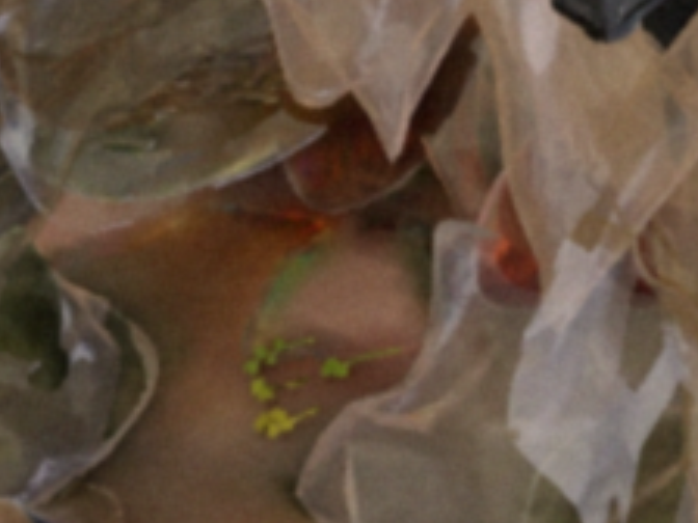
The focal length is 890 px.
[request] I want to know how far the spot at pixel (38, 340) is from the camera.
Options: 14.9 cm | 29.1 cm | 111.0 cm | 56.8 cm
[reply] 56.8 cm
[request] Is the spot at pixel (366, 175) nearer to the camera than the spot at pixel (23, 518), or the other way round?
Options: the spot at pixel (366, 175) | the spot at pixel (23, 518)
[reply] the spot at pixel (23, 518)
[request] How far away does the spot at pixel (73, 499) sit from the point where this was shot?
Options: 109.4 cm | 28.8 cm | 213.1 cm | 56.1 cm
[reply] 56.1 cm
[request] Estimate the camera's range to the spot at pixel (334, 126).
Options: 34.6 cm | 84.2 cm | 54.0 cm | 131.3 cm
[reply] 54.0 cm
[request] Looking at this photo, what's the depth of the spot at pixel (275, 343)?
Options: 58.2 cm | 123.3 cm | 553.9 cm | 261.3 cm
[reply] 58.2 cm
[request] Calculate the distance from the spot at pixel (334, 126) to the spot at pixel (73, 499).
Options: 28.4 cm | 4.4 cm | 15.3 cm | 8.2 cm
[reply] 28.4 cm
